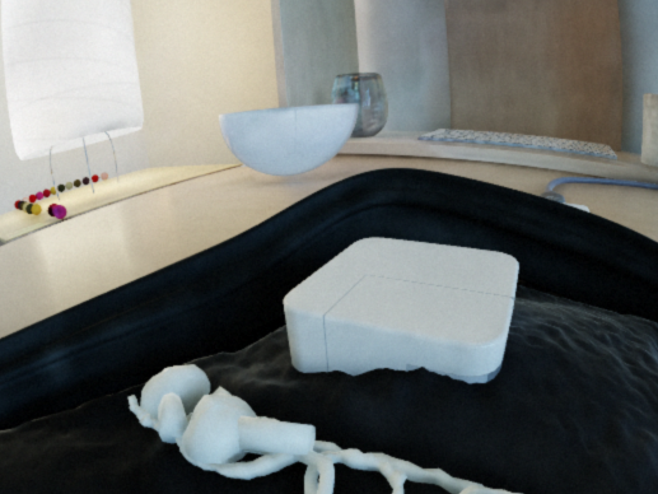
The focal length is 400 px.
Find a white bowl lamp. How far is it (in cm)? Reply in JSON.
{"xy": [283, 129], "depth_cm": 34.6}
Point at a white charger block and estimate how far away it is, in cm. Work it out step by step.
Position in the image: (343, 310)
Endpoints: (283, 301), (511, 315)
Apparent span = √((511 - 283)² + (315 - 301)²) = 228 px
Physical span ≈ 4.3 cm
Distance = focal length × physical span / apparent span = 400 × 4.3 / 228 = 7.5 cm
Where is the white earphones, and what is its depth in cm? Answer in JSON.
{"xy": [215, 422], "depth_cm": 5.9}
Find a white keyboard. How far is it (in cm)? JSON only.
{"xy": [491, 136], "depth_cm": 49.9}
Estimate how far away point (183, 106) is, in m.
1.093
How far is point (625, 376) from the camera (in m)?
0.063
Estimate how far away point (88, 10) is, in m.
0.504
